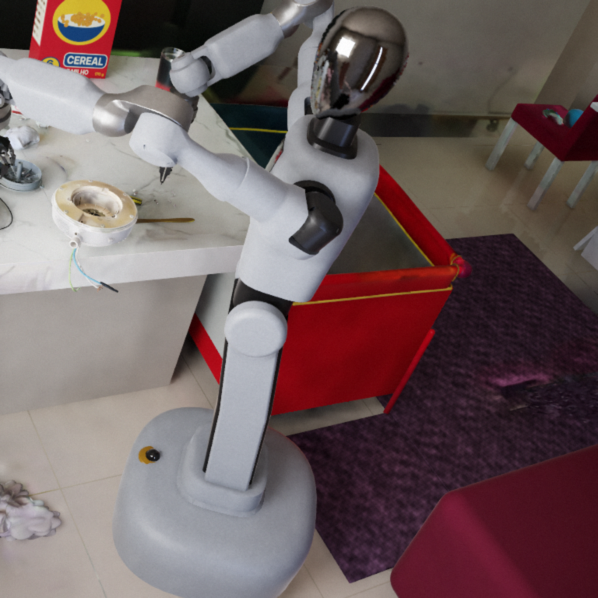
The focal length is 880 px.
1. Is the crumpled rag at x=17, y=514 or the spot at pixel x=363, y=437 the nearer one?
crumpled rag at x=17, y=514
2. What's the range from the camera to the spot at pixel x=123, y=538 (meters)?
2.36
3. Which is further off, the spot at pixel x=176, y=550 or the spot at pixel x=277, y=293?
spot at pixel x=176, y=550
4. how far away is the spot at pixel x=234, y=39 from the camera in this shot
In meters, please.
2.12
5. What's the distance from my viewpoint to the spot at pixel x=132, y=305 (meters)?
2.69
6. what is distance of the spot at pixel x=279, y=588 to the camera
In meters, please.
2.42
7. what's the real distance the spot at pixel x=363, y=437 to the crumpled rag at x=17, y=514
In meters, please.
1.25
